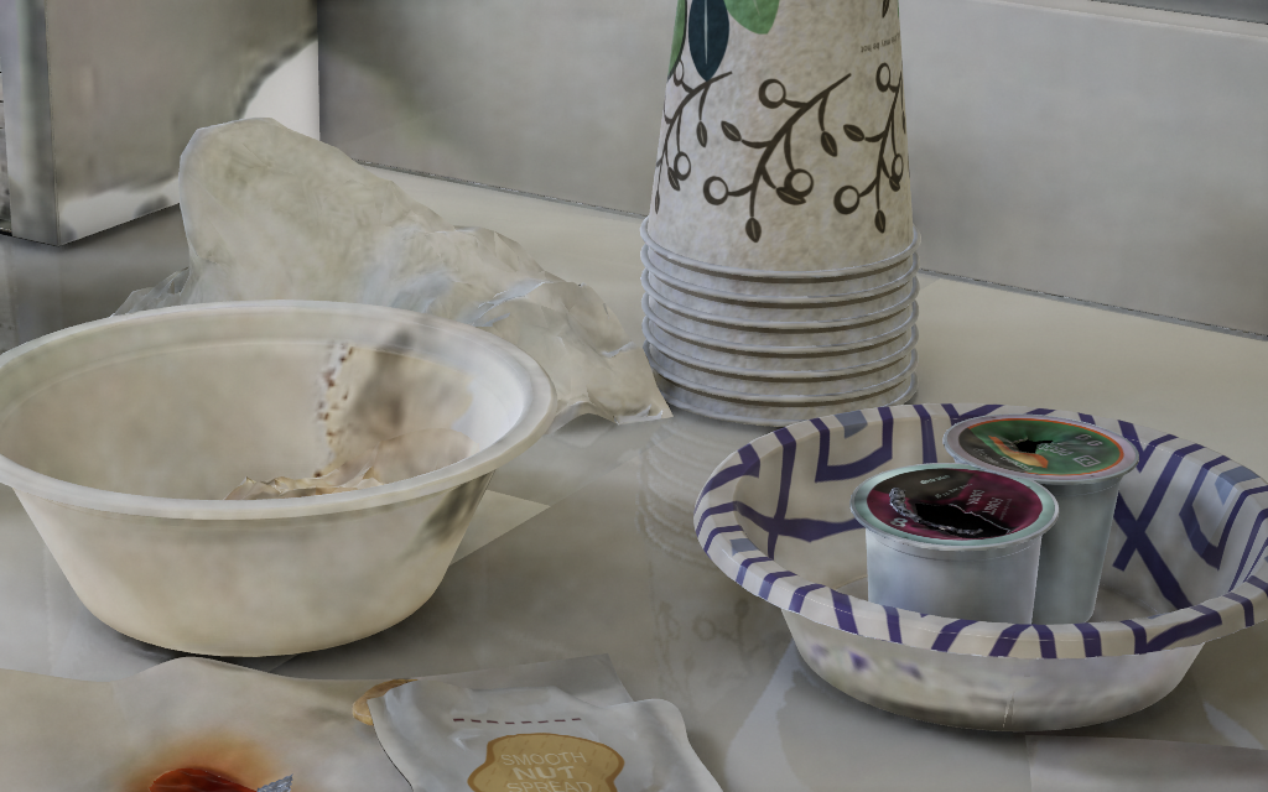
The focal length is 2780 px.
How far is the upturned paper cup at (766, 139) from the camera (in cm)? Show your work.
Real size: about 7.6 cm
Endpoints: (658, 139), (907, 139)
Size in pixels = 907 - 658 = 249 px
Distance from the camera = focal length * real size / size in pixels = 2780 * 7.6 / 249 = 84.9 cm
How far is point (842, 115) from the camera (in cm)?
83.0
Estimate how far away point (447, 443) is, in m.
0.759
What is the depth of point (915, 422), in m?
0.759
